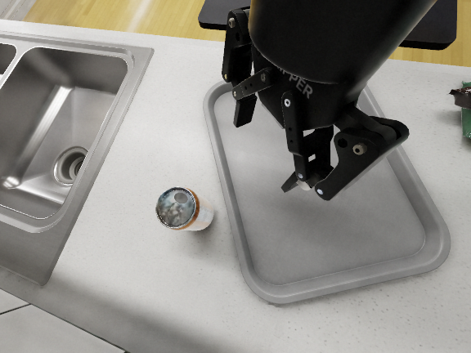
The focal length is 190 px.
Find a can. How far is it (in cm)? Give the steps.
Pixel: (178, 212)
Endpoints: (184, 187), (184, 230)
Size in the image = 230 - 187 = 43 px
Actual size ≈ 5.5 cm
Distance from the camera = focal length * actual size / size in the image = 190 * 5.5 / 43 = 24.3 cm
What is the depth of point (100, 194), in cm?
38.0
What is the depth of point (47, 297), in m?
0.338
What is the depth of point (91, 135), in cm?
58.1
